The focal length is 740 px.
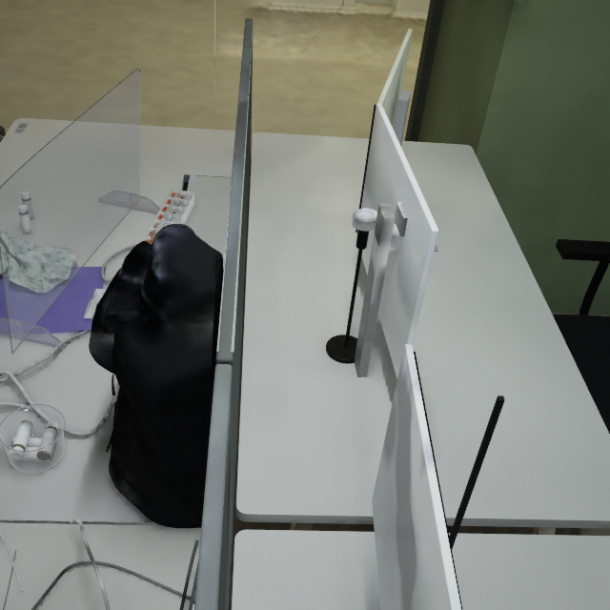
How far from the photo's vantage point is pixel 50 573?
1198mm

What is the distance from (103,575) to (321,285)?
0.92m

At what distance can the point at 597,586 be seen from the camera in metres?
1.26

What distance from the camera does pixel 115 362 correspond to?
1.13 metres

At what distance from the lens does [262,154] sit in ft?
7.97

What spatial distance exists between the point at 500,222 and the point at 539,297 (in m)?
0.37

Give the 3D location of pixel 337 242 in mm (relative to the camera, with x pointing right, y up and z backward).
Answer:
(91, 173, -2047)

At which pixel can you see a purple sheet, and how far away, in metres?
[57, 316], 1.698 metres

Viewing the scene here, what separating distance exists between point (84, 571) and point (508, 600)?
70.1 centimetres

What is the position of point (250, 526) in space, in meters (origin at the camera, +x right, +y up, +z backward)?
(-0.159, -0.643, -2.142)

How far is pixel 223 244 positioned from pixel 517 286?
789mm

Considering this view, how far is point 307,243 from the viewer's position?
2031mm

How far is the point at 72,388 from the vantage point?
1527 mm

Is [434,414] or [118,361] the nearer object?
[118,361]

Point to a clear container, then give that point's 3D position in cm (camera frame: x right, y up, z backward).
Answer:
(26, 464), at (-50.2, -28.7, -132.9)

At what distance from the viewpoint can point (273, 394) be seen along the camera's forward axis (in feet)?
5.12

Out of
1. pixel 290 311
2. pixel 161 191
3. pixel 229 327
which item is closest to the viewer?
pixel 229 327

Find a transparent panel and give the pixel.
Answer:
(97, 184)

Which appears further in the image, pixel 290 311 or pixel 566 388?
pixel 290 311

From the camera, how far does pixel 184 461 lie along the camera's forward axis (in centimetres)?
117.3
